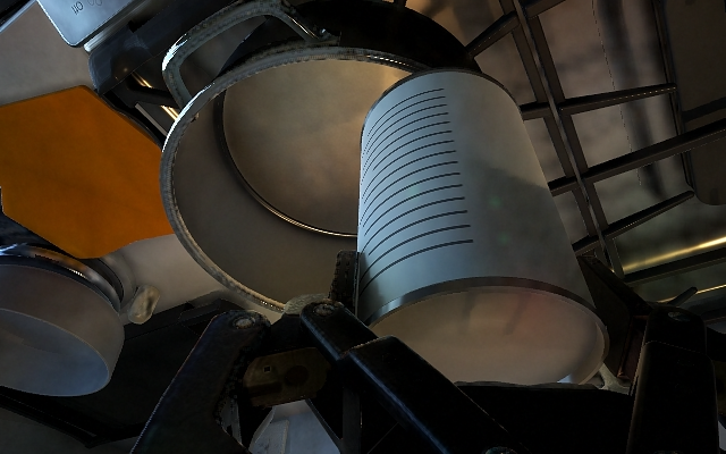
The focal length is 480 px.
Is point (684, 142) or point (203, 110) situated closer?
point (203, 110)

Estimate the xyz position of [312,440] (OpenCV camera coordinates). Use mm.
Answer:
(-79, 333, 744)

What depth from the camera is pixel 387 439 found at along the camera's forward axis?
0.083 m

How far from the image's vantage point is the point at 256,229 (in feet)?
1.260

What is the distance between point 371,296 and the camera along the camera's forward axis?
5.33 inches

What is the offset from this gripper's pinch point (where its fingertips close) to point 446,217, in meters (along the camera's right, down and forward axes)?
(-0.011, -0.018, -0.035)

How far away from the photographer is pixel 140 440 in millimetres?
78

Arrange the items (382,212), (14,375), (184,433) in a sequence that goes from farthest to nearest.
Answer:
1. (14,375)
2. (382,212)
3. (184,433)

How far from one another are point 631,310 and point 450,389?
69 mm

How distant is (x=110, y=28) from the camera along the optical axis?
0.339 meters

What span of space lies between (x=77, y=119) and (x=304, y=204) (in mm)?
204

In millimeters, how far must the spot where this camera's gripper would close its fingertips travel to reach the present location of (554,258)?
46

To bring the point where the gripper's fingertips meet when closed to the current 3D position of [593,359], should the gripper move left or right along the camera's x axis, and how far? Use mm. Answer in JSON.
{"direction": "right", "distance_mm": 34}

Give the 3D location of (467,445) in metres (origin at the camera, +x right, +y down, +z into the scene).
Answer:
(0.016, 0.033, 0.072)

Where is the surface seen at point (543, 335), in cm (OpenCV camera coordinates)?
(5.2, 3.1, 13.7)

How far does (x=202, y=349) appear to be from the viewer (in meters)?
0.101

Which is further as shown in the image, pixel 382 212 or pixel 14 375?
pixel 14 375

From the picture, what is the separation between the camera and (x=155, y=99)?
0.343 meters

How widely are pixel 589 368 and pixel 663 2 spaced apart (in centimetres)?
28.7

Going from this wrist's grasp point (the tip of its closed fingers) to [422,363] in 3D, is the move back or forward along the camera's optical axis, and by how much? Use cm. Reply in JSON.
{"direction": "back", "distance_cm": 8.0}

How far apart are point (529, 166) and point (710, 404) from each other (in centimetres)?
9.4

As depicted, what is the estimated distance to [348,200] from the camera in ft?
1.291

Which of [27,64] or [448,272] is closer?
[448,272]

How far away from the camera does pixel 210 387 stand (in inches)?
3.53

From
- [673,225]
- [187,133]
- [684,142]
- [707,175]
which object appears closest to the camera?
[187,133]

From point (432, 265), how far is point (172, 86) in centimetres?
18.9

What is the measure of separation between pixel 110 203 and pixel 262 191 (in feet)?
0.592
